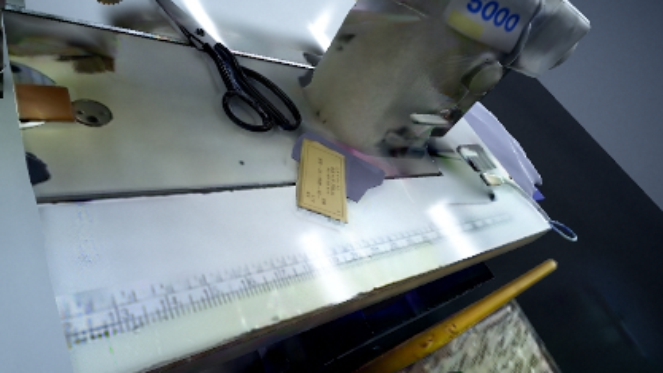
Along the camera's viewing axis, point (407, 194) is 427mm out.
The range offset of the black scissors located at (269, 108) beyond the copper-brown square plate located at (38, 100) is 114mm.
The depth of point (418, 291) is 1413mm.
